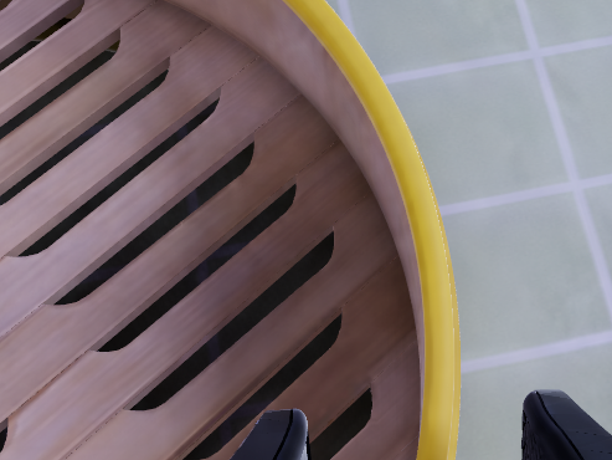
What's the straight distance from pixel (220, 149) over to pixel (13, 231)? Answer in millimetres. Answer: 46 millimeters.
What's the straight distance from pixel (375, 388) over to pixel (292, 255)? Answer in millimetres. Answer: 33 millimeters.
What's the straight distance from pixel (180, 239) over to pixel (101, 445)? Answer in millimetres. Answer: 44 millimeters.
Compute the depth of pixel (13, 231) in camera coordinates. Answer in millimetres. Answer: 185 millimeters.
depth of pixel (101, 445)
Answer in millimetres. Answer: 167 millimeters.
Give the depth of pixel (180, 239) relative to the camera. Answer in millimetres. Answer: 182 millimeters.
Quick one: depth of pixel (220, 149)? Answer in millimetres. Answer: 189 millimeters.
